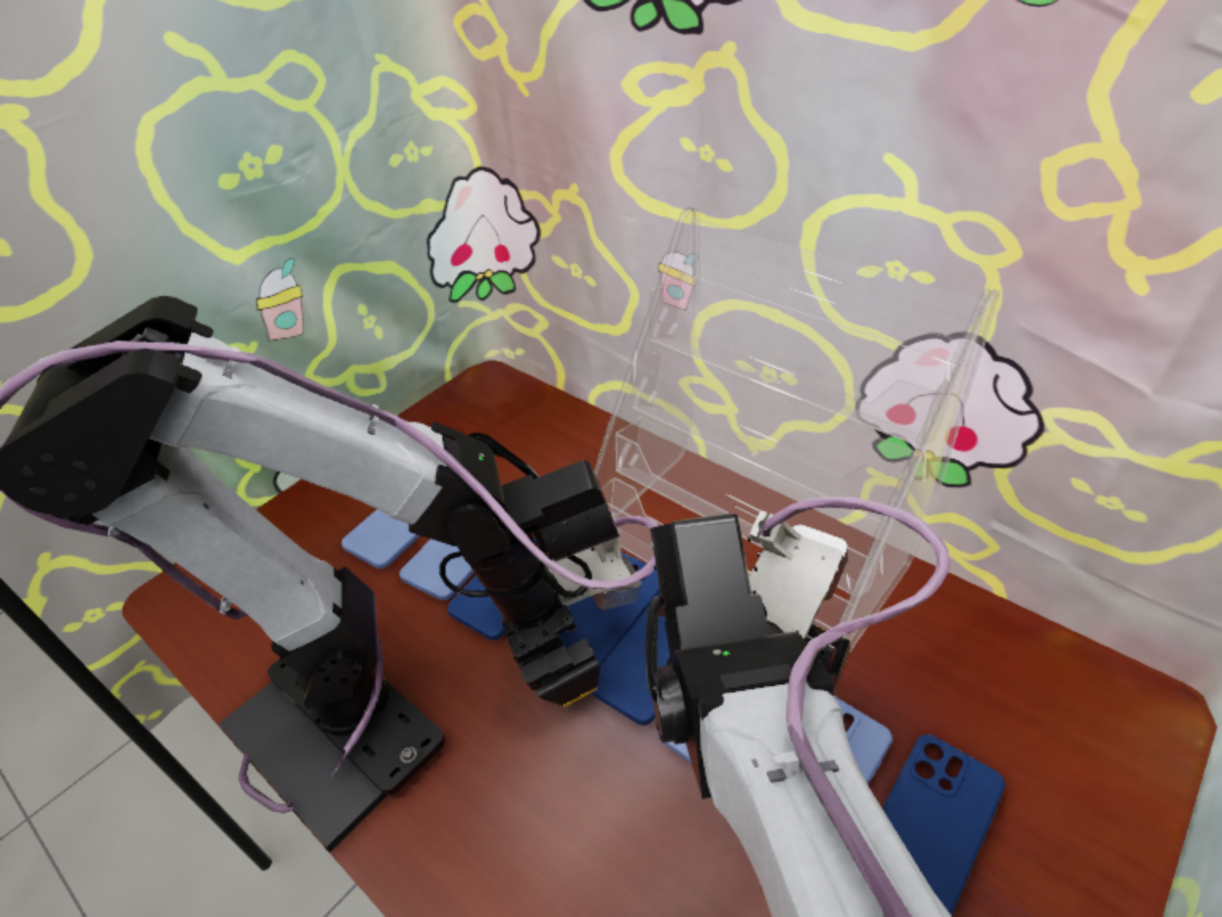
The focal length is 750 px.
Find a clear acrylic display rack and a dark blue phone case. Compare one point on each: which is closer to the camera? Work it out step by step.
Clear acrylic display rack: at (828, 349), depth ≈ 71.6 cm
Dark blue phone case: at (937, 844), depth ≈ 59.6 cm
Compare the depths: 59.6 < 71.6
Answer: dark blue phone case
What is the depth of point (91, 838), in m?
1.404
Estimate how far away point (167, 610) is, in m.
0.842
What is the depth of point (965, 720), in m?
0.681
